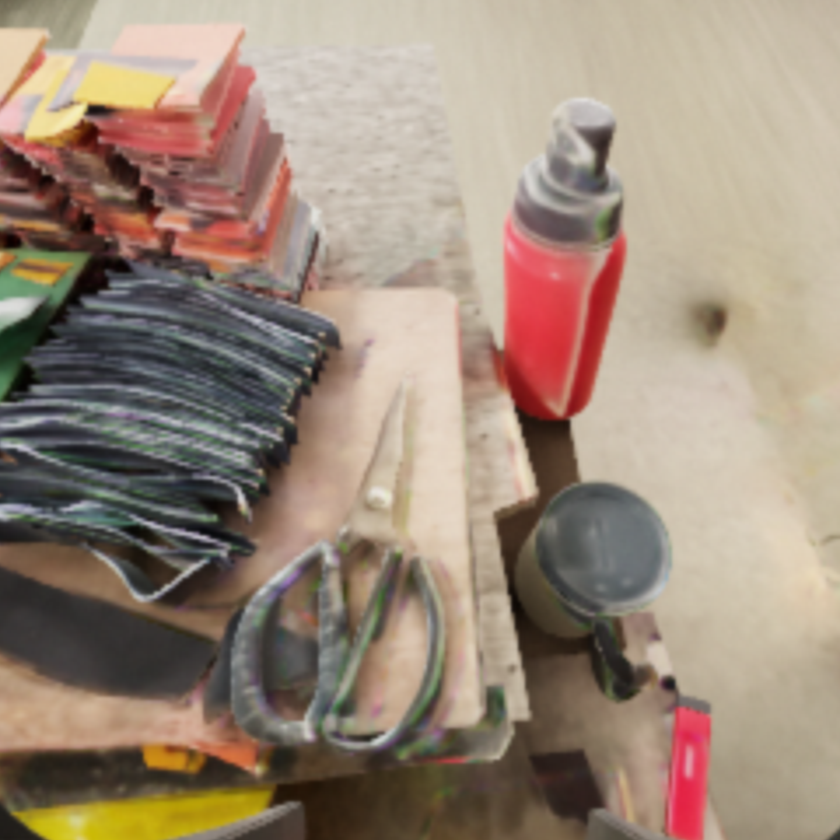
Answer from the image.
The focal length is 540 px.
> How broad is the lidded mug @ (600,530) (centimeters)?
It's about 9.4 cm across.
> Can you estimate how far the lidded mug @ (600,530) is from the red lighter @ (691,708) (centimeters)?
Around 17.4 cm.
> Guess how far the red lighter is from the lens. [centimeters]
I'd estimate 42.6 cm.
